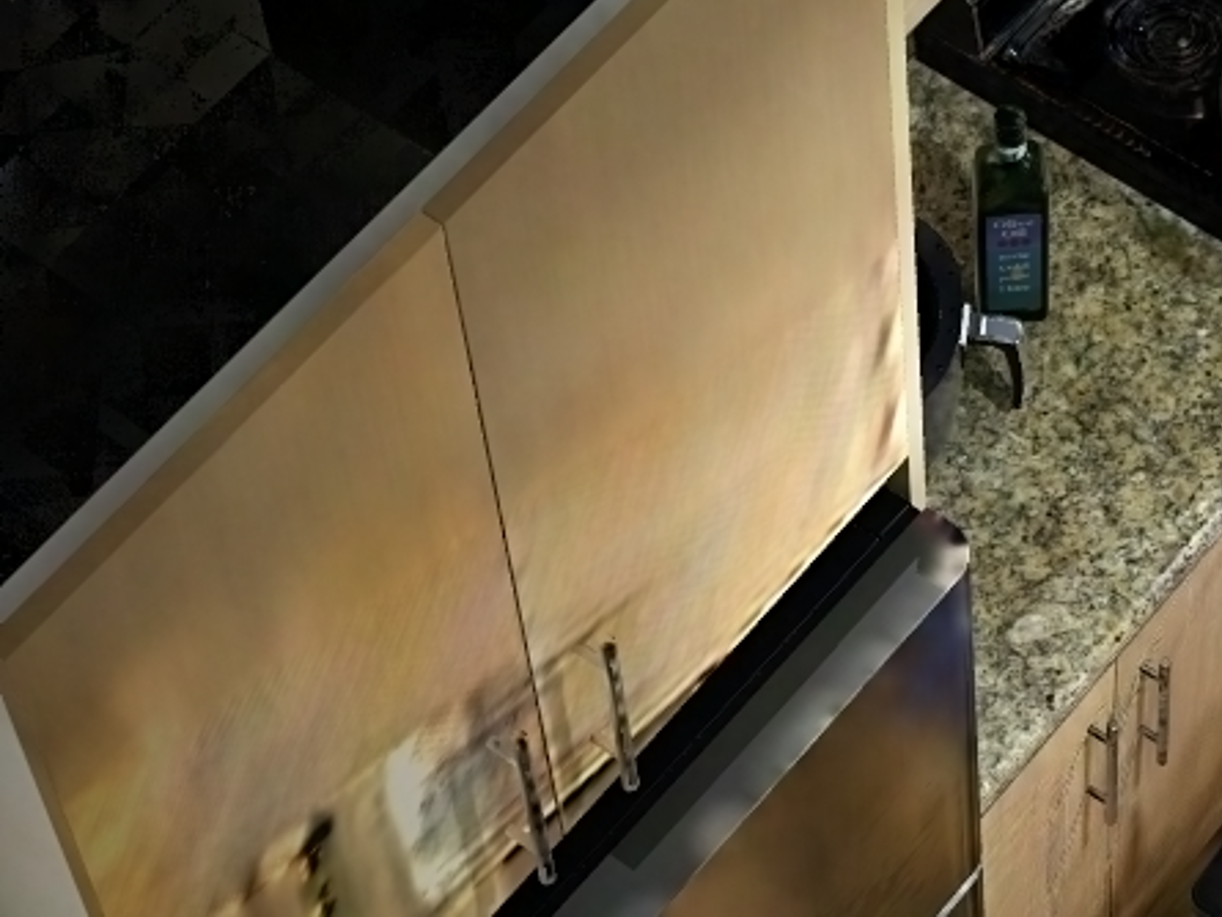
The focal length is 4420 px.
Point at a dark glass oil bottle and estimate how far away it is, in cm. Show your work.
Location: (1000, 193)
Edges: (975, 231), (1048, 231)
Size in the image = 1048 − 975 = 73 px
Physical size ≈ 7.3 cm
Distance from the camera = focal length × physical size / size in the image = 4420 × 7.3 / 73 = 442.0 cm
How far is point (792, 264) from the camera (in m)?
3.068
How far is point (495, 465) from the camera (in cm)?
284.6
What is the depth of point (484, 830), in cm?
313.3
